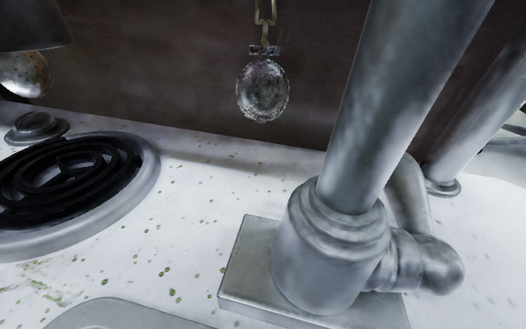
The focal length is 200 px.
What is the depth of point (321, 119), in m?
0.195
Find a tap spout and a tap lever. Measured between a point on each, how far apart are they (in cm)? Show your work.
Tap spout: at (382, 67), depth ≈ 3.9 cm
Tap lever: at (422, 254), depth ≈ 8.1 cm
Gap across the image ≈ 6.9 cm
Depth gap = 8.1 - 3.9 = 4.2 cm
Straight-line distance = √(gap across the image² + depth gap²) = √(6.9² + 4.2²) = 8.1 cm
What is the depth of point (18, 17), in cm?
3.7
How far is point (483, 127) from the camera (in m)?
0.140
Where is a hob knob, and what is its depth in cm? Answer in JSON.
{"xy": [45, 121], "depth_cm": 21.9}
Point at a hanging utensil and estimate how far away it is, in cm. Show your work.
Location: (267, 104)
Edges: (236, 90), (289, 90)
Span in the image = 289 - 236 = 53 px
Physical span ≈ 3.6 cm
Distance from the camera = focal length × physical span / span in the image = 200 × 3.6 / 53 = 13.6 cm
